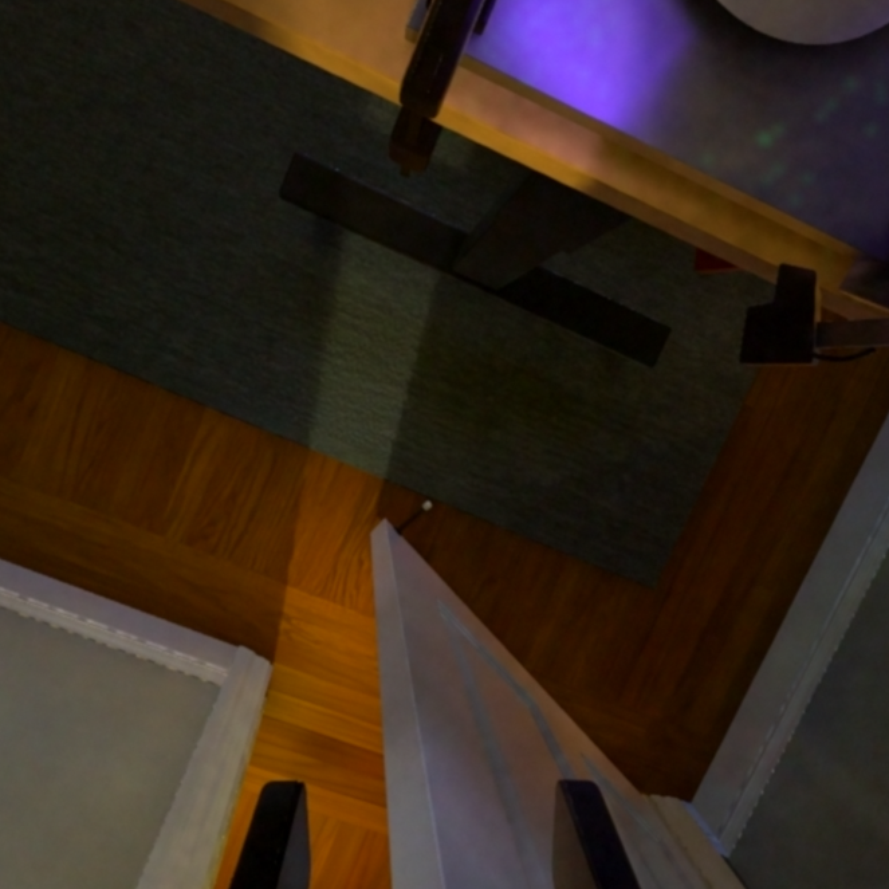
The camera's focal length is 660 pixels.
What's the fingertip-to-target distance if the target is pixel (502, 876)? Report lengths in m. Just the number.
0.346
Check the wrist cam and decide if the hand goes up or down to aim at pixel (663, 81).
up
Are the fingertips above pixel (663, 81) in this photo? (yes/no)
no
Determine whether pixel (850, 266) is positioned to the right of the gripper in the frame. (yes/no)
yes
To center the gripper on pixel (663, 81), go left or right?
right
